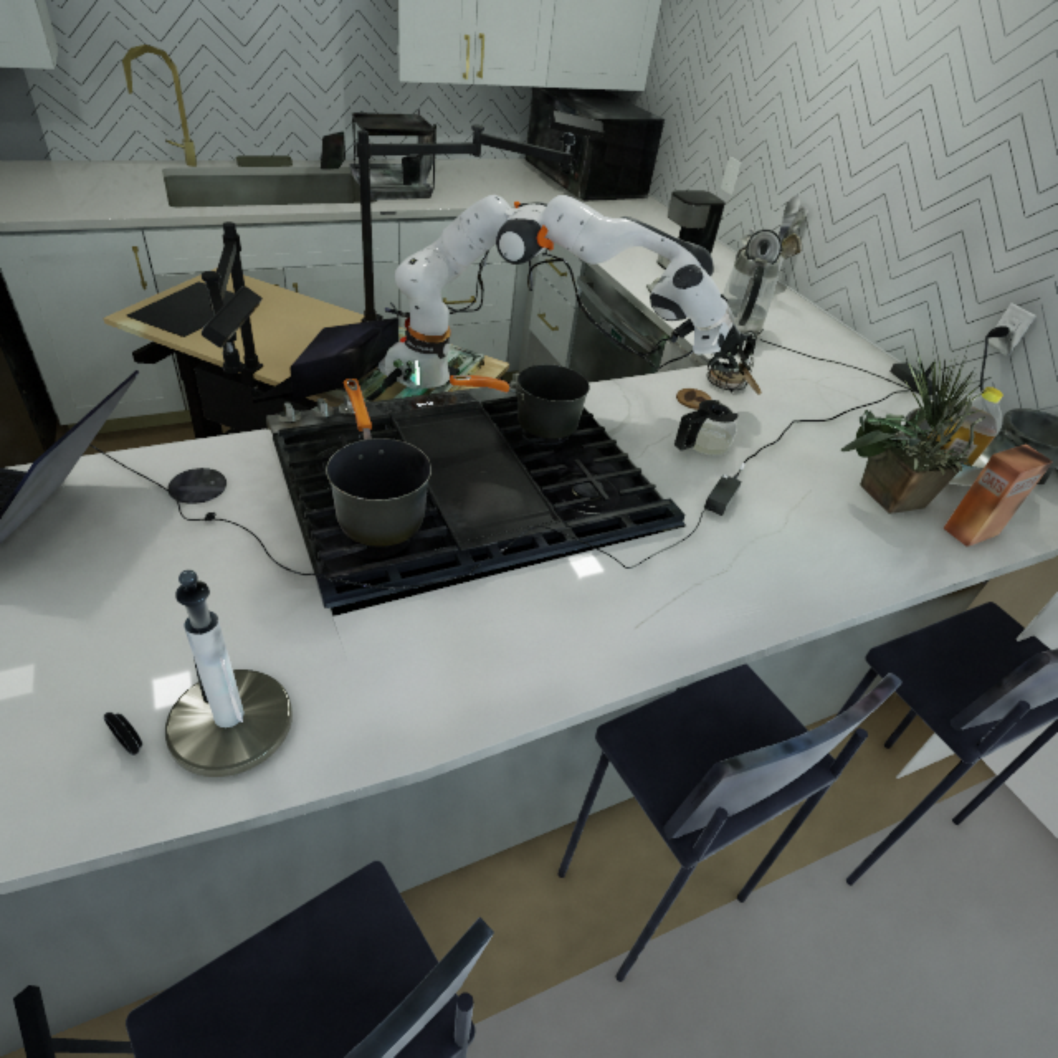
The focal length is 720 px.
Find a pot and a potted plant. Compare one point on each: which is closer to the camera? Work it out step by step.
Pot: pixel (382, 509), depth ~ 129.3 cm
Potted plant: pixel (900, 452), depth ~ 162.7 cm
Compare the depths: 129.3 < 162.7
Answer: pot
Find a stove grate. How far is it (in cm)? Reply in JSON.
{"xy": [286, 450], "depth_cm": 157.6}
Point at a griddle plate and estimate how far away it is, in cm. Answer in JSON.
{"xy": [455, 440], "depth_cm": 166.5}
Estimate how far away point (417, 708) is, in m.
1.152
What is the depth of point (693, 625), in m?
1.350
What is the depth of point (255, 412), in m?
2.293
